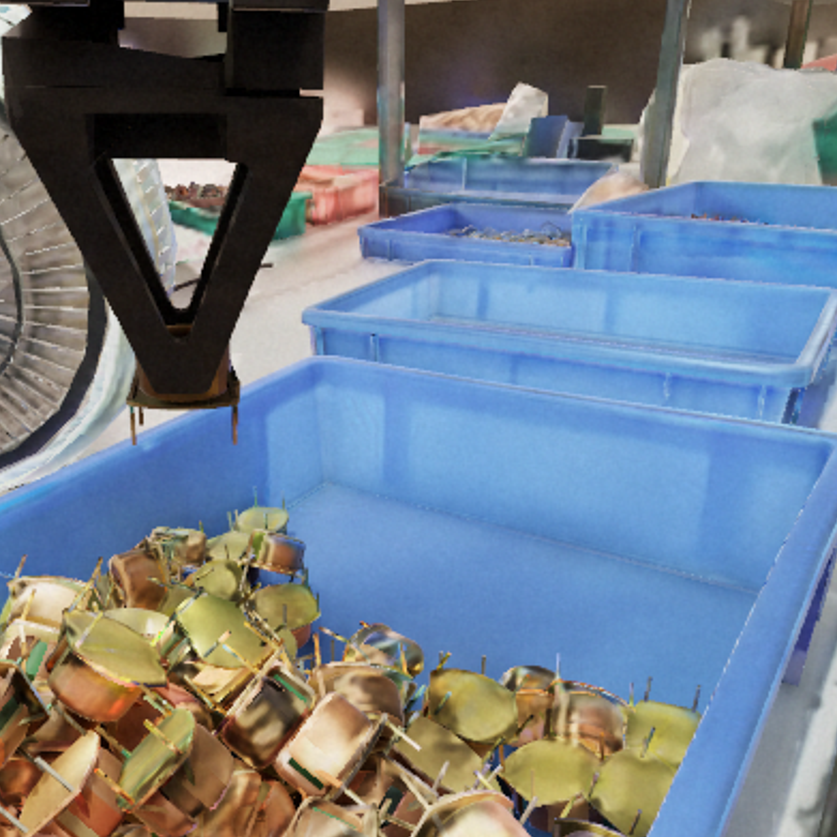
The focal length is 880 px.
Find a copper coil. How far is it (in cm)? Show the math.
Location: (165, 795)
Edges: (117, 805), (198, 724)
Size in the image = √((198 − 117)² + (805 − 724)²) = 115 px
Physical size ≈ 2.7 cm
Distance = focal length × physical size ÷ size in the image = 880 × 2.7 ÷ 115 = 20.7 cm
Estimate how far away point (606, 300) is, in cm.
79.2
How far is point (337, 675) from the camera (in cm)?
26.1
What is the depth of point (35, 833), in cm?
21.6
